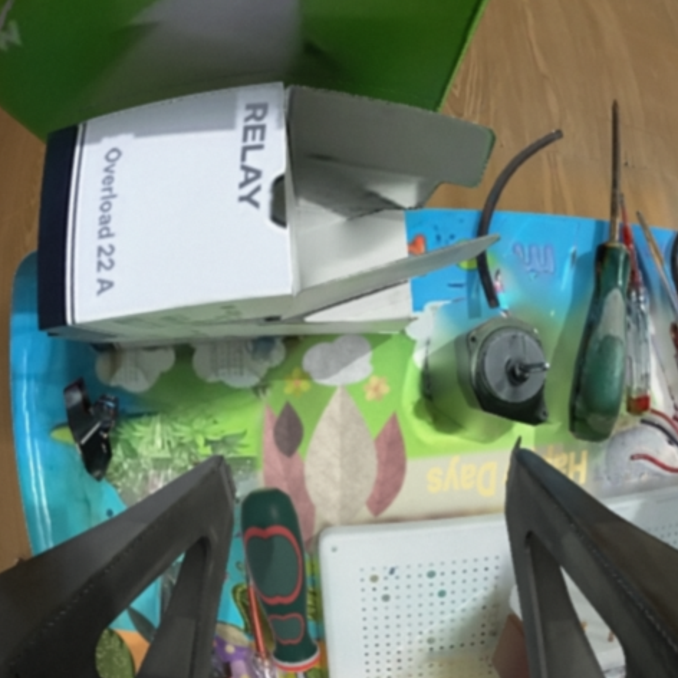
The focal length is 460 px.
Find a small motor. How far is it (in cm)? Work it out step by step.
Position in the image: (500, 388)
Opposite edges: (502, 316), (502, 417)
Apparent size = 417 - 316 = 101 px
True size ~ 4.8 cm
Distance from the camera = focal length * true size / apparent size = 460 * 4.8 / 101 = 21.9 cm
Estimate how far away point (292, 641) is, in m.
0.205
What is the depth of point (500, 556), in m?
0.224
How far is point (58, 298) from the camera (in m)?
0.121
